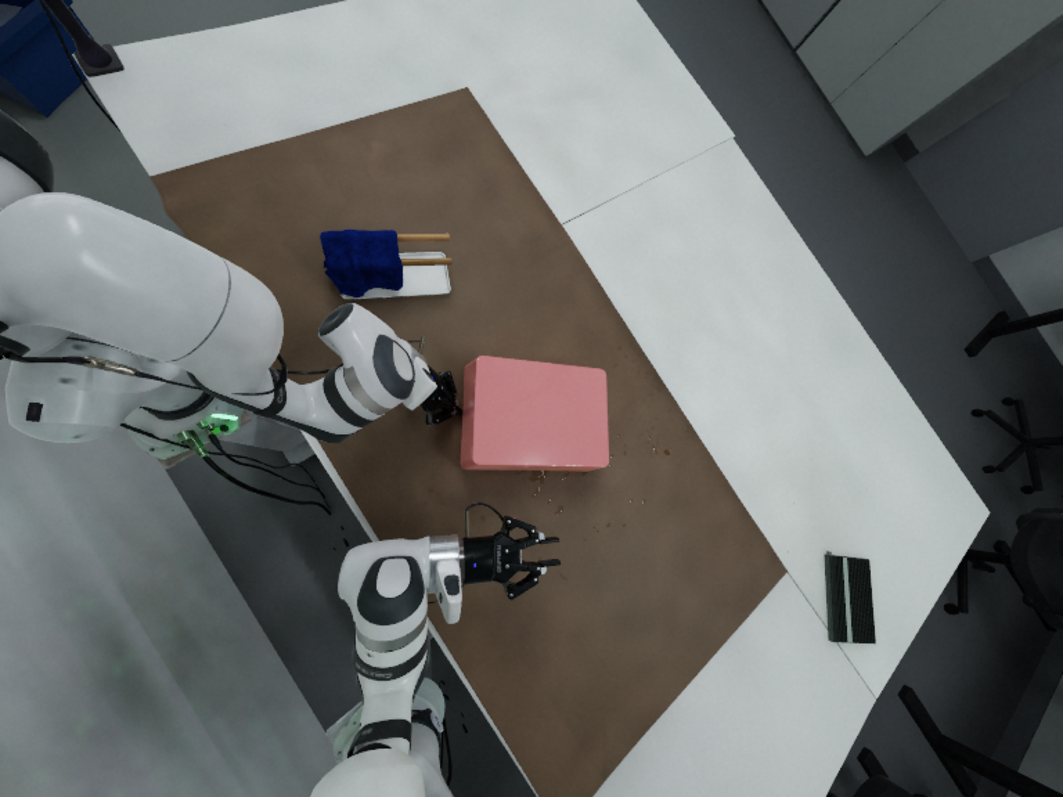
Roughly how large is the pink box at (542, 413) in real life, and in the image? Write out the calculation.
Actual size ≈ 32.3 cm
Opposite edges: (462, 412), (607, 414)
Size in pixels = √((607 − 462)² + (414 − 412)²) = 145 px
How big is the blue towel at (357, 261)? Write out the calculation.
Actual size ≈ 14.7 cm
Opposite edges: (323, 266), (399, 257)
Size in pixels = √((399 − 323)² + (266 − 257)²) = 77 px
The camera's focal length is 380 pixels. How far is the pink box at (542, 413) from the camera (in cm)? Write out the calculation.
Depth = focal length × actual size ÷ size in pixels = 380 × 32.3 ÷ 145 = 84.6 cm
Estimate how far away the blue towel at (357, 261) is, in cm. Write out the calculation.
Depth = focal length × actual size ÷ size in pixels = 380 × 14.7 ÷ 77 = 72.5 cm
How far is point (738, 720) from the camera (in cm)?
91.4
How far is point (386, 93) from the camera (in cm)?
100.6
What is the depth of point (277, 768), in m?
1.02
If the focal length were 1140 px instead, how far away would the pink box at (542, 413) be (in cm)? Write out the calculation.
Depth = focal length × actual size ÷ size in pixels = 1140 × 32.3 ÷ 145 = 253.9 cm
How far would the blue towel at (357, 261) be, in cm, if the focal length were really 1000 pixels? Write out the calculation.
Depth = focal length × actual size ÷ size in pixels = 1000 × 14.7 ÷ 77 = 190.9 cm
